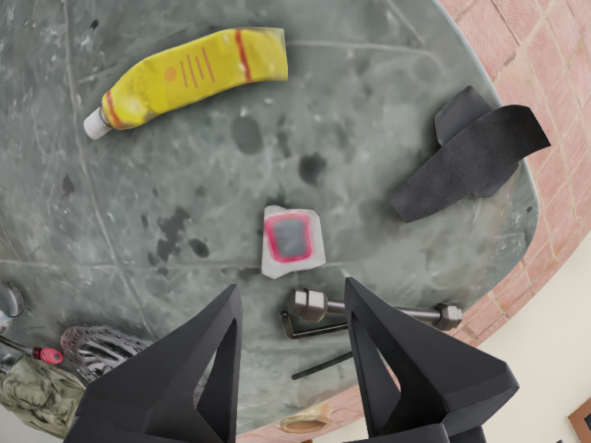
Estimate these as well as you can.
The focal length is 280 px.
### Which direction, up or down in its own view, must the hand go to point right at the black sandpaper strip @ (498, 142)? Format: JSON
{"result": "up"}

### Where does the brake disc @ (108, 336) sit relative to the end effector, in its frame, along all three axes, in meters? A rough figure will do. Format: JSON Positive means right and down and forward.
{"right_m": -0.15, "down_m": 0.09, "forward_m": 0.03}

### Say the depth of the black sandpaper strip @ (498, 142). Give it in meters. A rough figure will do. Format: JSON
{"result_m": 0.12}

